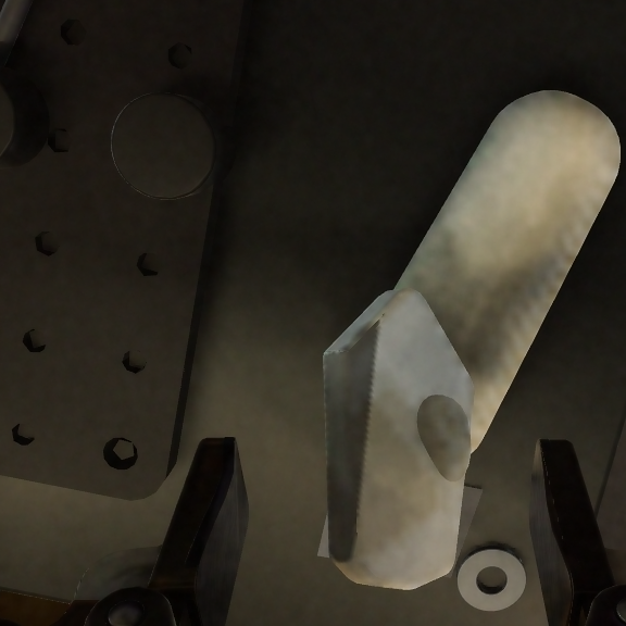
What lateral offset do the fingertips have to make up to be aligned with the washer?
Right by 2.2 cm.

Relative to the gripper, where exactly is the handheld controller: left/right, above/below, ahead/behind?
Right by 1.1 cm, up by 0.8 cm, forward by 1.1 cm.

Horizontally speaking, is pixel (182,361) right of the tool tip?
No.

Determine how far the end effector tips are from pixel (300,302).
6.7 cm.

